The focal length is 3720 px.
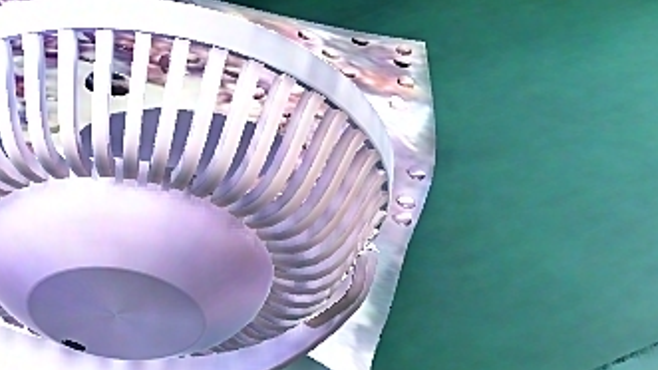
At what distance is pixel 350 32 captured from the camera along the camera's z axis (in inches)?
55.74

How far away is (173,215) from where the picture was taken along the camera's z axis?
1.029 m

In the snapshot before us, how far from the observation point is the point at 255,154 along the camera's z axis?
1.024m

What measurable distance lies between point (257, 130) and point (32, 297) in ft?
0.271

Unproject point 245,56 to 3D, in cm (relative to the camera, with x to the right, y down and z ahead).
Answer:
(-2.3, -3.5, 102.4)

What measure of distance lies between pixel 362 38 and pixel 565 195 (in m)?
0.109

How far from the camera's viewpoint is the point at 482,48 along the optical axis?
1437mm

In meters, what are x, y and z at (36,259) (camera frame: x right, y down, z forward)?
(-0.082, 0.021, 1.040)

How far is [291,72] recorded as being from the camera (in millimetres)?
1030

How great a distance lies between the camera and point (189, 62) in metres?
1.348

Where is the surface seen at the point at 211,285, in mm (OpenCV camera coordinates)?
(-33, 28, 1043)

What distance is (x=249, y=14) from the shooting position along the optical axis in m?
1.407

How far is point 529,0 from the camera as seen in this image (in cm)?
147.9

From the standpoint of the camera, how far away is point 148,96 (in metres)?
1.319
